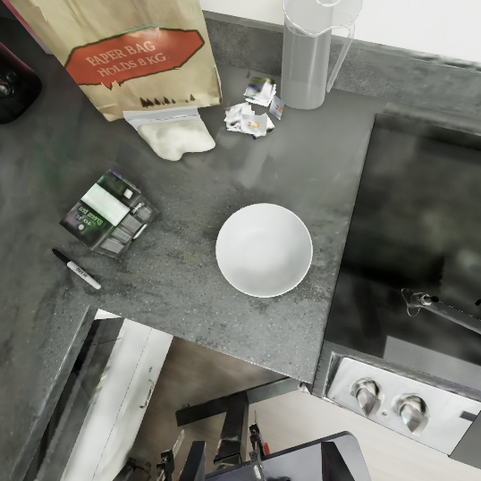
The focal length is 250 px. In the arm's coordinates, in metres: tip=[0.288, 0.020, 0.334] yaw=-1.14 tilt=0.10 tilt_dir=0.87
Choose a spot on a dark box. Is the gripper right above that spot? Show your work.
Dark box: pixel (100, 230)
Spot straight below the gripper: (259, 351)
Error right in the image ~ -0.279 m
Error up in the image ~ 0.211 m
Image right, in the arm's axes = (cos(yaw), sin(yaw)) = (cos(-1.14), sin(-1.14)) = (0.418, -0.909)
Image up, in the arm's axes = (-sin(yaw), cos(yaw)) = (0.909, 0.418)
Move = error right * image right + error up * image up = -0.279 * (0.418, -0.909) + 0.211 * (0.909, 0.418) = (0.075, 0.342) m
New position = tip + move = (0.288, 0.020) + (0.075, 0.342) = (0.363, 0.362) m
Length of the move = sqrt(0.075**2 + 0.342**2) = 0.350 m
Lined up (within 0.02 m)? 0.350 >= 0.02, so no
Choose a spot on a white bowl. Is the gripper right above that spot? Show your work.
White bowl: pixel (258, 251)
Spot straight below the gripper: (259, 351)
Error right in the image ~ 0.000 m
Error up in the image ~ 0.188 m
Image right, in the arm's axes = (cos(yaw), sin(yaw)) = (cos(-1.14), sin(-1.14)) = (0.418, -0.909)
Image up, in the arm's axes = (-sin(yaw), cos(yaw)) = (0.909, 0.418)
Move = error right * image right + error up * image up = 0.000 * (0.418, -0.909) + 0.188 * (0.909, 0.418) = (0.171, 0.079) m
New position = tip + move = (0.288, 0.020) + (0.171, 0.079) = (0.459, 0.099) m
Length of the move = sqrt(0.171**2 + 0.079**2) = 0.188 m
Lined up (within 0.02 m)? 0.188 >= 0.02, so no
